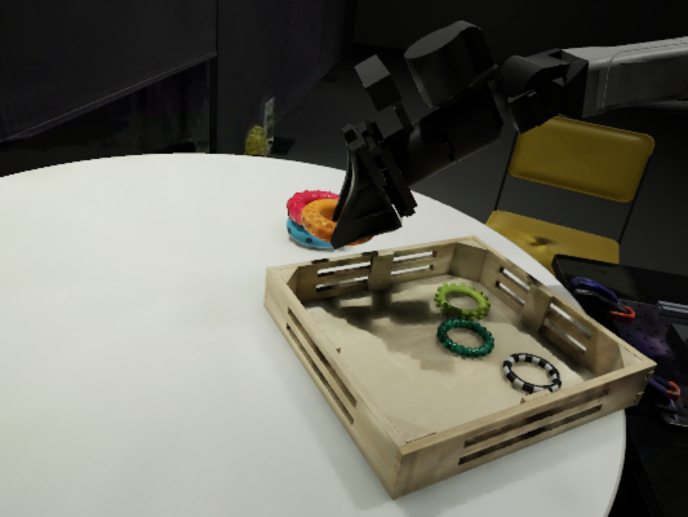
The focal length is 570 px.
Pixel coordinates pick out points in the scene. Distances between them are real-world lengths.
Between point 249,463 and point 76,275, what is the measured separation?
0.347m

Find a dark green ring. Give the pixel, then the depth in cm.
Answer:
(484, 334), 64.8 cm

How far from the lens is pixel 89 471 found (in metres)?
0.442

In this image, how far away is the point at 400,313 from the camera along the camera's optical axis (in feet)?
2.235

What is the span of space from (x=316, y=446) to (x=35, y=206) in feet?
1.894

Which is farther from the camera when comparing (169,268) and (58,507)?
(169,268)

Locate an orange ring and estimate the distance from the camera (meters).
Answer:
(313,213), 0.636 meters

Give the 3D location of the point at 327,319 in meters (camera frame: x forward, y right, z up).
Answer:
(0.651, -0.019, -0.070)

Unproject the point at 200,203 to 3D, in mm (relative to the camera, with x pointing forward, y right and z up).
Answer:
(882, -223, 85)

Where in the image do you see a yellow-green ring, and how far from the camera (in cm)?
(462,313), 67.8 cm

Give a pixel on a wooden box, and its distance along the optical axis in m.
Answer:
[439, 401], 0.557 m

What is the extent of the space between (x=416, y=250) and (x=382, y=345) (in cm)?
15.5

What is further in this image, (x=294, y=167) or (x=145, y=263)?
(x=294, y=167)

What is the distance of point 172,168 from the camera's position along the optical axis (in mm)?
990

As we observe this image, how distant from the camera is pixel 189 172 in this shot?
38.73 inches

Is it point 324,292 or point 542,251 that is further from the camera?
point 542,251

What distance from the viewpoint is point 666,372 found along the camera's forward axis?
0.805 metres

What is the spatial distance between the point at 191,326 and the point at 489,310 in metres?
0.359

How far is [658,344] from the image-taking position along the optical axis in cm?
86.8

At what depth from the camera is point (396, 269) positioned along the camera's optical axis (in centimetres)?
72.6

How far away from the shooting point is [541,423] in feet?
1.673
